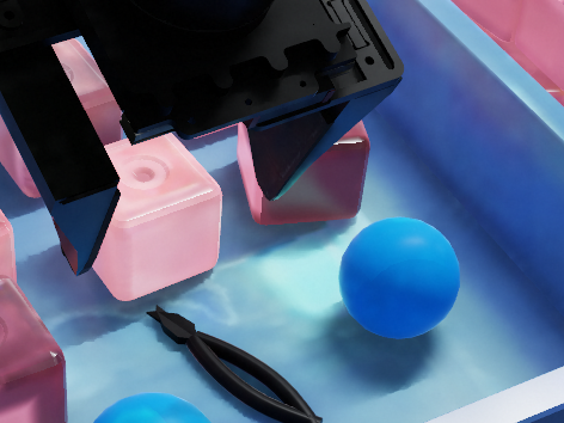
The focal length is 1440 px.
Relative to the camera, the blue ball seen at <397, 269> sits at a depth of 64.4 cm.
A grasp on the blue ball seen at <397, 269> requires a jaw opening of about 5.5 cm.
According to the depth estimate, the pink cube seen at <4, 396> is 58.6 cm from the camera.
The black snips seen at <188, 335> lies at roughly 66.7 cm from the camera.
